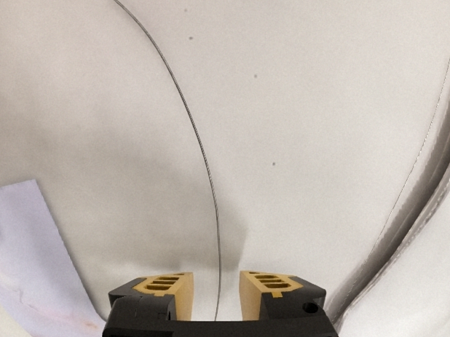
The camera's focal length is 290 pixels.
Distance from the claw tips to point x=179, y=247 is estimated at 3.0 cm.
The approach-axis offset between the TCP and point x=92, y=300 is 2.0 cm.
Relative to the gripper, point x=92, y=300 is on the left.
Measured in the wrist cam image, point x=92, y=300's vertical distance from the end effector's aim line is 3.2 cm down.
